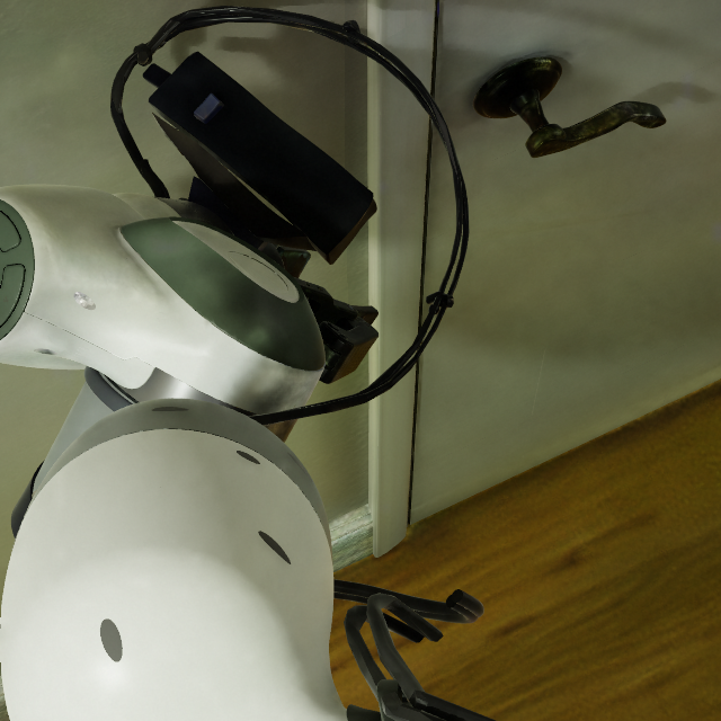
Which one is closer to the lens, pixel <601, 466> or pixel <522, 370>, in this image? pixel <522, 370>
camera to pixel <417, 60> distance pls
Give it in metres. 1.31
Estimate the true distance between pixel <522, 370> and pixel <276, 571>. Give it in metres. 1.38
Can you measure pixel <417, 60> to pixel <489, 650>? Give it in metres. 1.05
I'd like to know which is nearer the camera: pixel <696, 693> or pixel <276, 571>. pixel <276, 571>
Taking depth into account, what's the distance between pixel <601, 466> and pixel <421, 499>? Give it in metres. 0.23
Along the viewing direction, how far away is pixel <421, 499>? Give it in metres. 2.21
